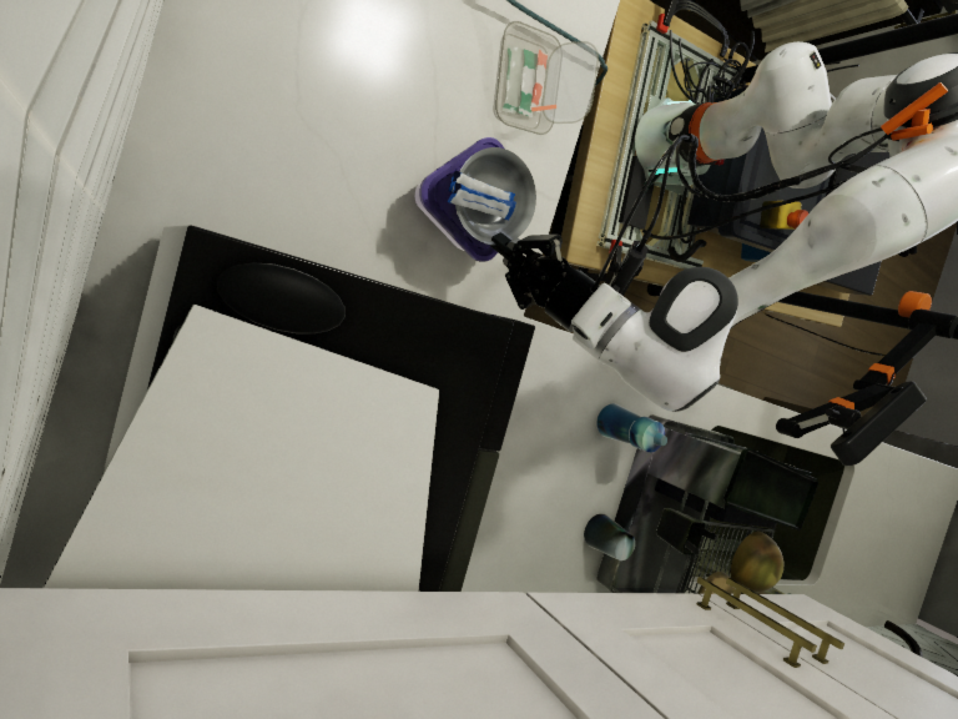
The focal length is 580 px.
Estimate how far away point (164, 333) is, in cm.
46.3
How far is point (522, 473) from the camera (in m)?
1.11
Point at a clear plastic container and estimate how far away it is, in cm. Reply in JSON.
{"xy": [523, 84], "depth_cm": 92.5}
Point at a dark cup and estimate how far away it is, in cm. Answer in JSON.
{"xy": [619, 539], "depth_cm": 116.6}
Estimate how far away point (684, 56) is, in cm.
134.4
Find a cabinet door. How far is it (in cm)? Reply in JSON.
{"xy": [677, 660], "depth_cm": 62.7}
